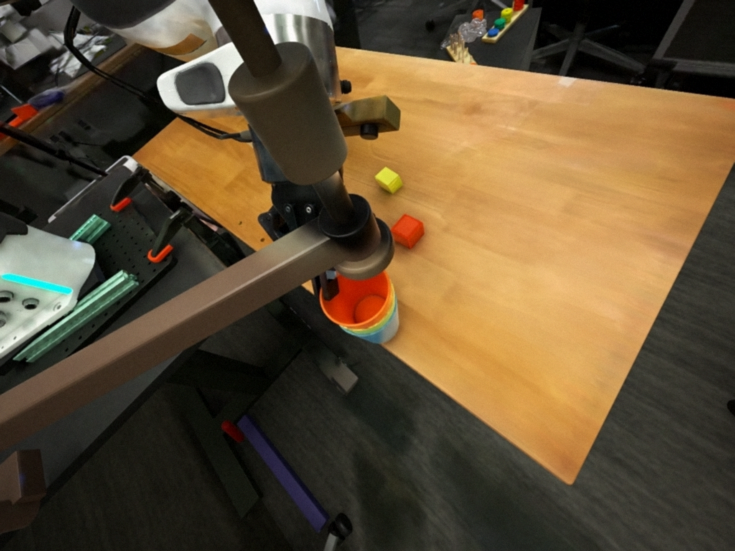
Distance, the red cube block seen at [411, 232] to the crumpled clear bag seen at [466, 32]?

Straight line: 1.076 m.

Range to the crumpled clear bag seen at [466, 32]?

Its depth is about 1.042 m.

Which of the wooden pegboard seen at [459, 54] and the red cube block seen at [411, 232] is at the greater distance from the camera?

It would be the wooden pegboard.

what's the real distance the yellow cube block seen at [388, 181] to the wooden pegboard seen at [459, 54]

Somewhere around 0.855 m.

which of point [245, 146] and the yellow cube block seen at [388, 181] does the camera see from farther away

Point [245, 146] is further.

